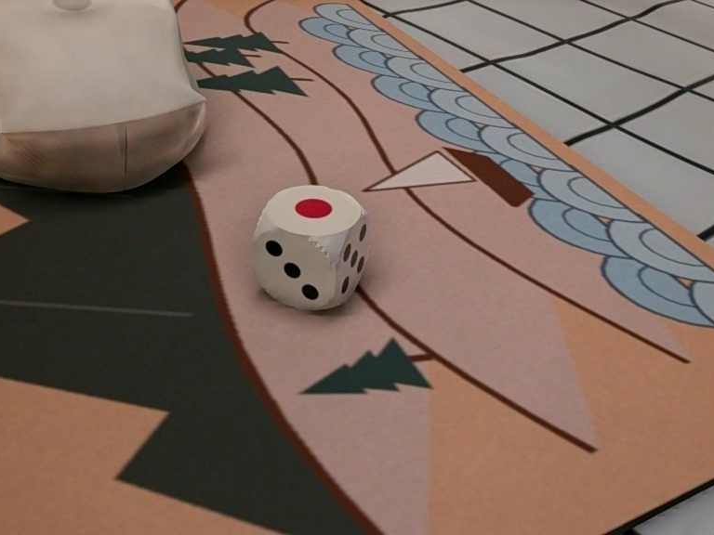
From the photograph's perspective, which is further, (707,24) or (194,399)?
(707,24)

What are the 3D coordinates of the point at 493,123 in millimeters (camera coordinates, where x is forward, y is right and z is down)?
(225, 36, -38)

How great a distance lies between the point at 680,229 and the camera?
0.186 metres

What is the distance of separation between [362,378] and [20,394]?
5.4 cm

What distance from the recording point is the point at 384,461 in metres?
0.128

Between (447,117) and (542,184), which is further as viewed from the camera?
(447,117)

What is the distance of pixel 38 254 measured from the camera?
166mm

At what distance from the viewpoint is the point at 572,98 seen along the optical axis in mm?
247

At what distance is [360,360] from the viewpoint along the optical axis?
146 mm

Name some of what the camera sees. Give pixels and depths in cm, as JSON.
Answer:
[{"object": "white die", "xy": [306, 240], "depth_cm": 14.6}]

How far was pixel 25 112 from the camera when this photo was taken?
0.561 feet

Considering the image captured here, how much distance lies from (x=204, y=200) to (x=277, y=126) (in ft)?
0.129

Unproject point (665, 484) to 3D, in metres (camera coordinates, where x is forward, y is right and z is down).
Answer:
(0.126, 0.047, 0.033)

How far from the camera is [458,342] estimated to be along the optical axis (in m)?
0.151

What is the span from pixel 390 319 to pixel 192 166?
0.225 feet

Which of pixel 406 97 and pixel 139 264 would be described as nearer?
pixel 139 264

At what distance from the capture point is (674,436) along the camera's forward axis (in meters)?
0.135

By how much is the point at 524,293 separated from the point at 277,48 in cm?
13.1
